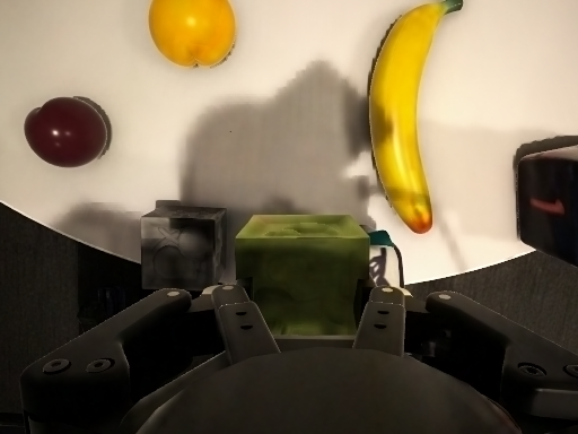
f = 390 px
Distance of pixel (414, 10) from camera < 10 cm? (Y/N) N.
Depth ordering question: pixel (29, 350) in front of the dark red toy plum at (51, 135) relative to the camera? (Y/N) N.
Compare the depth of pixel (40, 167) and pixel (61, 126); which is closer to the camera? Pixel (61, 126).
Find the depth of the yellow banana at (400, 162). 29.4 cm.
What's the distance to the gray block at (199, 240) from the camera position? 28.4 cm.
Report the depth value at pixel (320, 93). 31.9 cm.
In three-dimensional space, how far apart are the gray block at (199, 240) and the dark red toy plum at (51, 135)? 12.6 cm.
